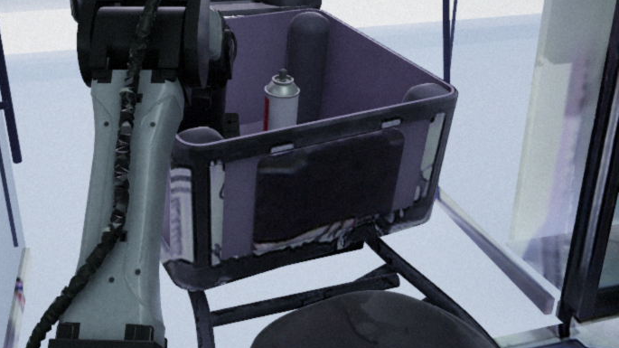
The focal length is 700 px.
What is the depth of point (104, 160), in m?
0.486
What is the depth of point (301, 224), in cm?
83.9
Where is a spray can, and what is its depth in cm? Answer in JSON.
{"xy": [282, 99], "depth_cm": 102.6}
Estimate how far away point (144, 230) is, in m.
0.468
